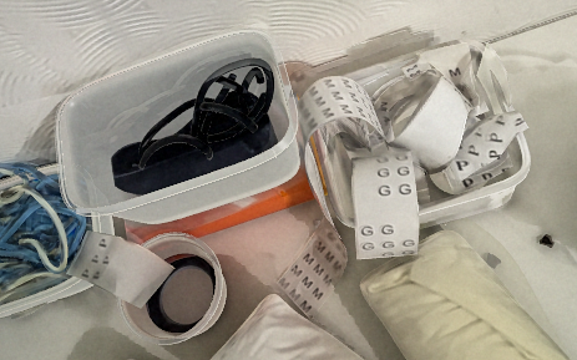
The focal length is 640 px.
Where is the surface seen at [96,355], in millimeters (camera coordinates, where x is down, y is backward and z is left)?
(158, -590, 173)

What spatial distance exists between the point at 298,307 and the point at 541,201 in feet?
0.737

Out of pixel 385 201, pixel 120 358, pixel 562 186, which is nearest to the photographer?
pixel 385 201

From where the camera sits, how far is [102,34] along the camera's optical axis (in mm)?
468

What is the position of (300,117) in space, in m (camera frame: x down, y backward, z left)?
(-0.048, -0.498, -0.010)

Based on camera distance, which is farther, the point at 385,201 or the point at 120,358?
the point at 120,358

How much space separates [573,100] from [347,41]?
8.16 inches

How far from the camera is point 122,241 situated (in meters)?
0.548

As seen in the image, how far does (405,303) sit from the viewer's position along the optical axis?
0.479 m

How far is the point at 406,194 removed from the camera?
0.472 meters

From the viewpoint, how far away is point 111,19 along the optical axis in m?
0.455

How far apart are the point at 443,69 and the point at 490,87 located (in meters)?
0.041

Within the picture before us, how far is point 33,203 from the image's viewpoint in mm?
601

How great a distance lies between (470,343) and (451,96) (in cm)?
18.3

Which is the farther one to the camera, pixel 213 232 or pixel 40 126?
pixel 213 232

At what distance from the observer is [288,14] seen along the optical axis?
0.497 meters

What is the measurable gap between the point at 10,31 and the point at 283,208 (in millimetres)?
270

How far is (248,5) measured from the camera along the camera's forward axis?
477mm

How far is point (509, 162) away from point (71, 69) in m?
0.343

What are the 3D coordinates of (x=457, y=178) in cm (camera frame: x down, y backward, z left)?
(-0.1, -49.9, -13.2)

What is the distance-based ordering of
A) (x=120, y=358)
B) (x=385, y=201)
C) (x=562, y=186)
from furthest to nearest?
(x=120, y=358)
(x=562, y=186)
(x=385, y=201)

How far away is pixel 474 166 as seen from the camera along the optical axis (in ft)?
1.598

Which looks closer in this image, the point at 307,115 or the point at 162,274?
the point at 307,115
